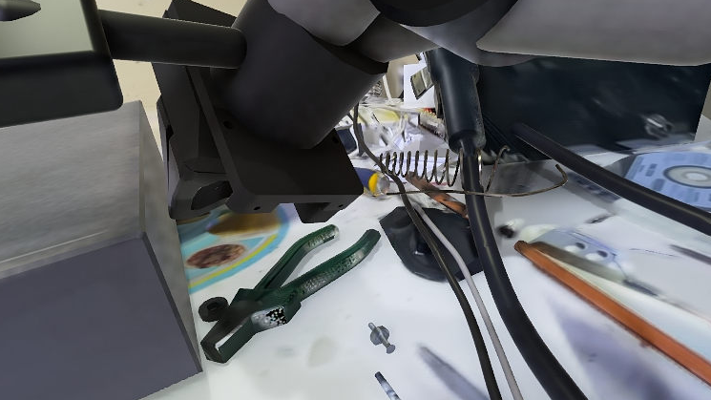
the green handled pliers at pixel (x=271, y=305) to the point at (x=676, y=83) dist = 40.9 cm
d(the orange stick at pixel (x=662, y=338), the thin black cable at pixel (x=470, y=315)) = 9.0 cm
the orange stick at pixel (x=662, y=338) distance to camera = 20.0 cm
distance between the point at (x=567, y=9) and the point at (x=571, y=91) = 33.5 cm
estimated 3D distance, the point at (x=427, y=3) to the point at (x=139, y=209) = 15.8 cm
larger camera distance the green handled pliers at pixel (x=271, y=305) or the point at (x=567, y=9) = The green handled pliers at pixel (x=271, y=305)
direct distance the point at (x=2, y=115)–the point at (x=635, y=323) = 27.0 cm
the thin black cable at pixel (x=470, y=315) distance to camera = 23.2 cm
